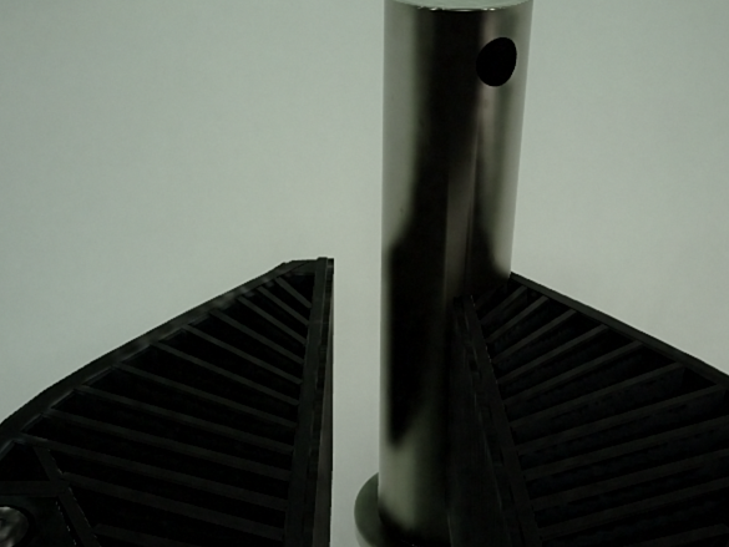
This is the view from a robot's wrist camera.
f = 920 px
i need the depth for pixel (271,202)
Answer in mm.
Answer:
Close to 180 mm.
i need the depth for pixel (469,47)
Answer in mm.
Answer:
Close to 78 mm.
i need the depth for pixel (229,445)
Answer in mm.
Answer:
Close to 67 mm.
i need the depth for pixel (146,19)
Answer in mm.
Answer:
Close to 190 mm.
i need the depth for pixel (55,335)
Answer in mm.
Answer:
Close to 169 mm.
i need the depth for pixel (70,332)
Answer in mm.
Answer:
Close to 169 mm.
